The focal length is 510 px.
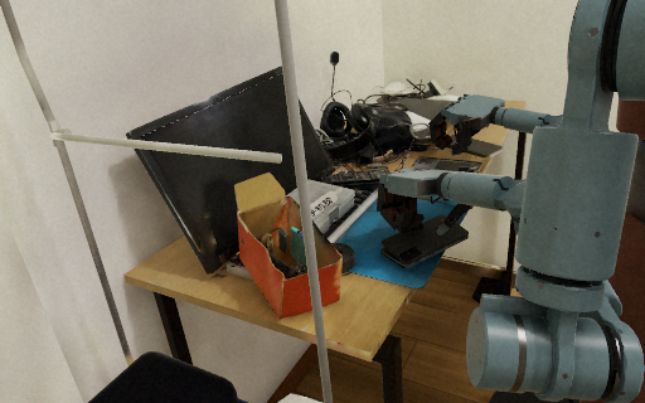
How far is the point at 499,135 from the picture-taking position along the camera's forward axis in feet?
4.674

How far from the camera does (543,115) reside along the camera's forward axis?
1.067 m

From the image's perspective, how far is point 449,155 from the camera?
1.329m

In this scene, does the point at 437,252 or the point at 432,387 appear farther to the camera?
the point at 432,387

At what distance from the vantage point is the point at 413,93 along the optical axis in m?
1.714

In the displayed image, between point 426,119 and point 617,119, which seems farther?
point 426,119

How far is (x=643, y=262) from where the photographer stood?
783mm

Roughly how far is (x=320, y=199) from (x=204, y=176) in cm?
22.5

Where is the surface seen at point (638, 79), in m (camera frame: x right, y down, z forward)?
(0.237, -0.091, 0.380)

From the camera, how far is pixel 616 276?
837 millimetres

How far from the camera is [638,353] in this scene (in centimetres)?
43.5

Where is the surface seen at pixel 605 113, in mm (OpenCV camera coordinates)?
(242, -75, 433)

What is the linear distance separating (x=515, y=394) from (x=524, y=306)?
2.892 feet

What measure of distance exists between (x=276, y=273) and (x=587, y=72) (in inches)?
19.36

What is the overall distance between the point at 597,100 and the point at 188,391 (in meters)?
0.598

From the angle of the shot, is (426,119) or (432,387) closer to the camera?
(426,119)

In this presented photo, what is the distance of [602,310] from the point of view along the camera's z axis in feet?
1.593
